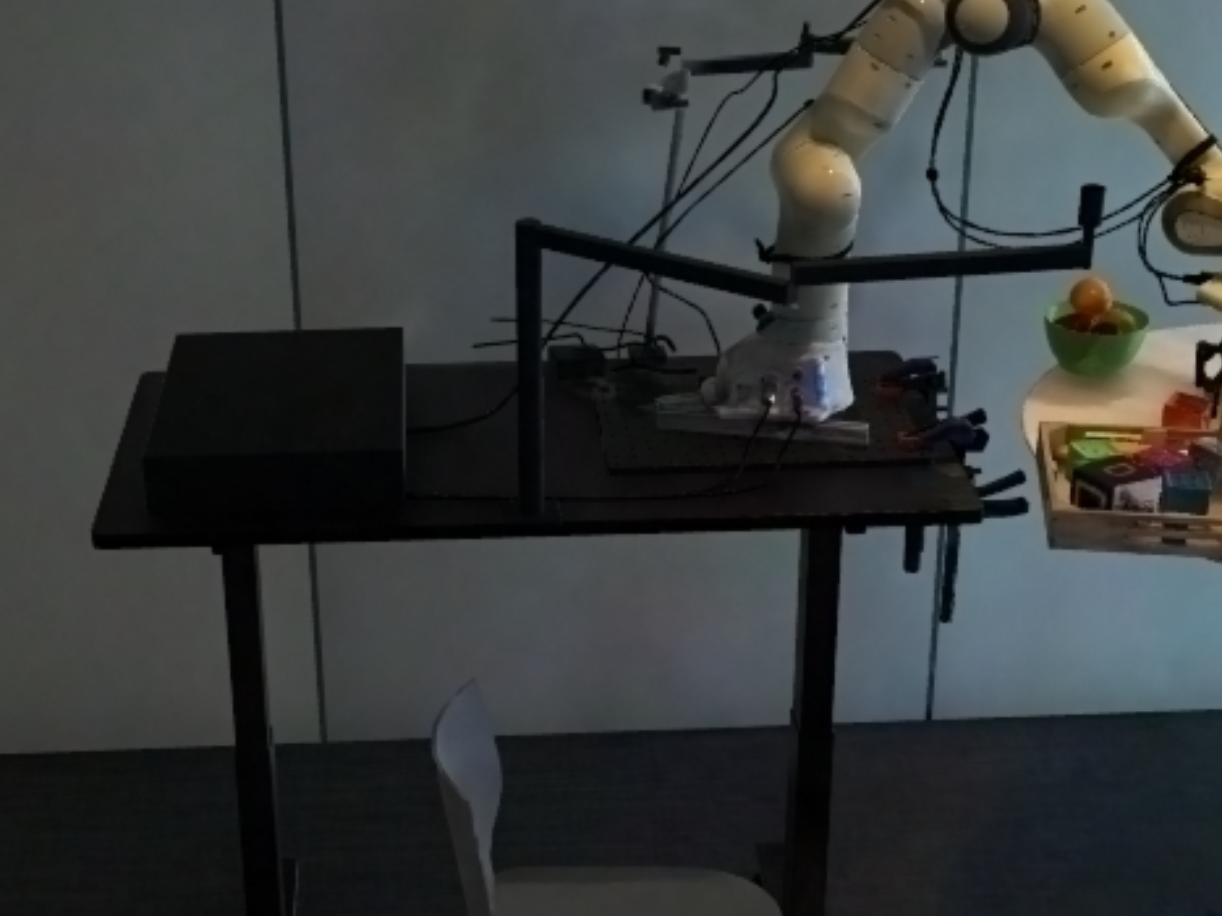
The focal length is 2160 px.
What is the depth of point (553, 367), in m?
3.398
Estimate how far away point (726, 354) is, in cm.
317.6
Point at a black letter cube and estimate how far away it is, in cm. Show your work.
Location: (1113, 477)
Edges: (1070, 484), (1161, 484)
Size in pixels = 1161 − 1070 = 91 px
Actual size ≈ 11.0 cm
Depth = focal length × actual size / size in pixels = 2160 × 11.0 / 91 = 261.1 cm
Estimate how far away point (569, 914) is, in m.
3.111
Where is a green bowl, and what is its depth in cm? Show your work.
Location: (1097, 349)
Edges: (1046, 338), (1143, 338)
Size in pixels = 1143 − 1046 = 97 px
Actual size ≈ 13.8 cm
Depth = focal length × actual size / size in pixels = 2160 × 13.8 / 97 = 307.3 cm
